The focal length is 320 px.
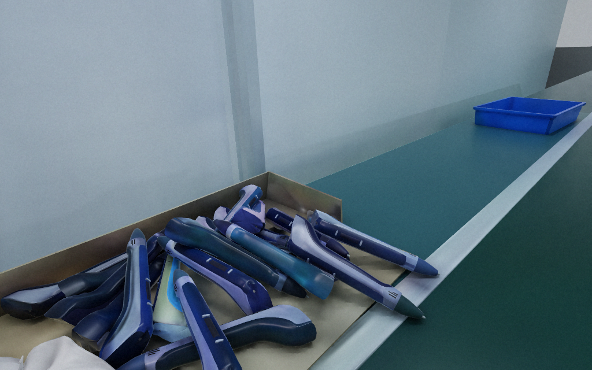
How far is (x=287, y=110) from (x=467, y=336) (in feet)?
6.125

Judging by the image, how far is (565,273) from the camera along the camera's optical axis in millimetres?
416

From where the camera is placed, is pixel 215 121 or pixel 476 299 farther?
pixel 215 121

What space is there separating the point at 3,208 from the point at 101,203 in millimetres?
369

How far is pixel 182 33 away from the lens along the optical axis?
1695mm

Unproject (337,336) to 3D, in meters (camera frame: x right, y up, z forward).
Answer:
(0.042, -0.154, 0.330)

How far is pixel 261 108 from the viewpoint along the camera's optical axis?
192.6cm

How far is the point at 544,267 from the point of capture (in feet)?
1.403

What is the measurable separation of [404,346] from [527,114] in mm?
1037

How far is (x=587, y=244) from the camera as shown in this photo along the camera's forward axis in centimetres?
47.3

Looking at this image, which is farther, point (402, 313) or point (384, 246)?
point (384, 246)

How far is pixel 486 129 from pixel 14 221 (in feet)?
6.402

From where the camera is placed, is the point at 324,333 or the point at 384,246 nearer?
the point at 324,333

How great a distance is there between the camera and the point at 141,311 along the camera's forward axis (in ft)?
1.038

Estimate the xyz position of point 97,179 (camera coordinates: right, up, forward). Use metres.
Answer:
(-0.983, 0.027, 1.603)

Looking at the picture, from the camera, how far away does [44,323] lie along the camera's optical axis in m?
0.361

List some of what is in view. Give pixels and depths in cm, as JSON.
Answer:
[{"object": "pen", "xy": [290, 267], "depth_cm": 38.2}, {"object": "blue tray", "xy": [548, 111], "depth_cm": 126.2}]

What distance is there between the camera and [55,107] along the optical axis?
55.72 inches
